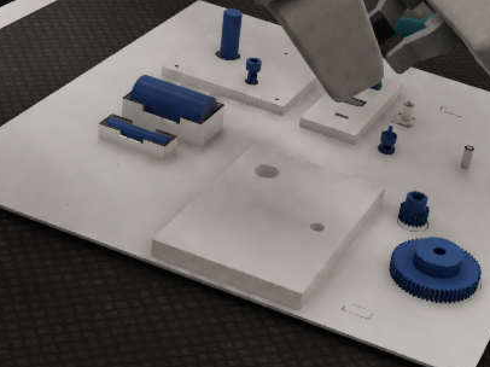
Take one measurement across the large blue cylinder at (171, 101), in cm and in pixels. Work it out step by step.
Actual size ≈ 5.9 cm
Opposite edges: (132, 89), (209, 114)
Size in pixels = √((209 − 132)² + (114 − 89)²) = 81 px
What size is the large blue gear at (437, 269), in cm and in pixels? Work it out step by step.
Actual size ≈ 6.0 cm
Opposite edges: (389, 260), (480, 278)
Size in pixels = √((480 − 389)² + (278 − 260)²) = 93 px
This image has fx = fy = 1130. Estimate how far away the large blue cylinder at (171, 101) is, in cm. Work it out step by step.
Depth = focal length × actual size / size in pixels = 1130 × 5.9 / 81 = 82.3 cm
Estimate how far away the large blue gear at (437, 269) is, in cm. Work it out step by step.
Depth = focal length × actual size / size in pixels = 1130 × 6.0 / 93 = 72.9 cm
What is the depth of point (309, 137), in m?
0.879
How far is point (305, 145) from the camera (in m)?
0.868
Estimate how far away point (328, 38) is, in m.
0.656
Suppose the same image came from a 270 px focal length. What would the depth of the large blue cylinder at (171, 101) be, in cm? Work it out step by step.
Depth = focal length × actual size / size in pixels = 270 × 5.9 / 81 = 19.7 cm
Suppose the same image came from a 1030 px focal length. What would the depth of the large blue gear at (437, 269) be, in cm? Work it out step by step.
Depth = focal length × actual size / size in pixels = 1030 × 6.0 / 93 = 66.5 cm
